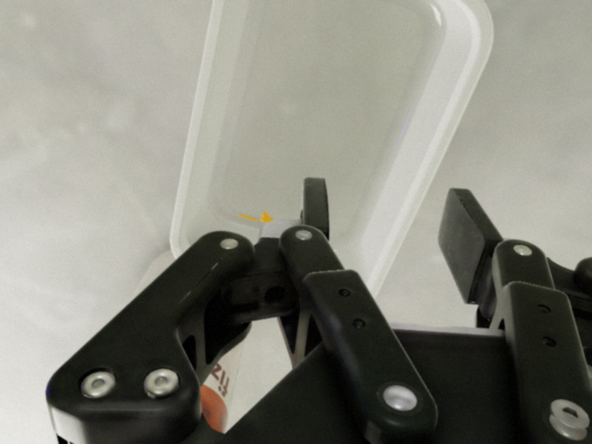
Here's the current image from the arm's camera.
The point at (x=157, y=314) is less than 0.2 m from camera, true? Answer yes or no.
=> Yes
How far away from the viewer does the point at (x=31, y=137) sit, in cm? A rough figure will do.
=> 26 cm
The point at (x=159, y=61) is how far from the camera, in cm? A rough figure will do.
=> 24 cm
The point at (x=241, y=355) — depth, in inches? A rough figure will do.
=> 10 in
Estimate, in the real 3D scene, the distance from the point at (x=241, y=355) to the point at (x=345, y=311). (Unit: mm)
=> 168 mm
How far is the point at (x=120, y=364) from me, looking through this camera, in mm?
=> 83 mm
